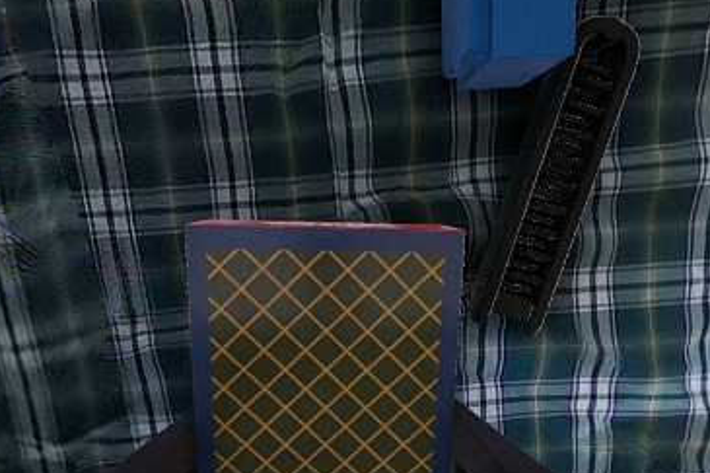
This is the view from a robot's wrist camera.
the black hair clip measured length (metres): 0.09
the black hair clip seen at (553,246)–the blue toy block seen at (491,2) distance (metres): 0.07
the black hair clip physical width (metres): 0.02
depth of the blue toy block (metres): 0.10
